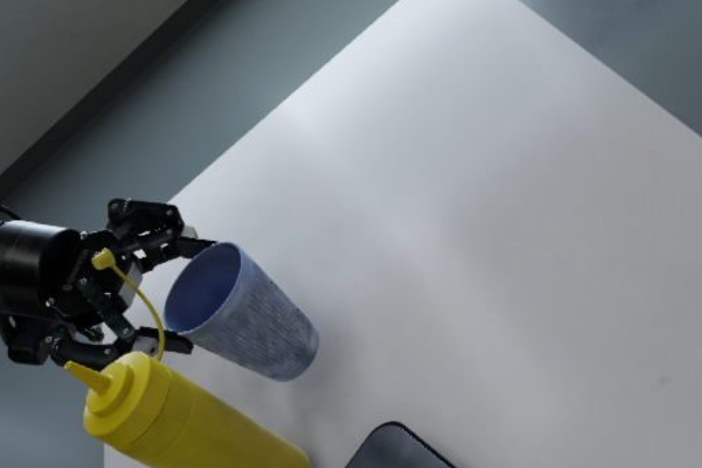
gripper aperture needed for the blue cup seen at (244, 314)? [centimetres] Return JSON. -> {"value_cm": 7.2}
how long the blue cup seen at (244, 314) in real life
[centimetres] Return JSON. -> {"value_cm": 12.4}
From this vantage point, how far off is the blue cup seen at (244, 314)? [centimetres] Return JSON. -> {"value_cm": 56.4}
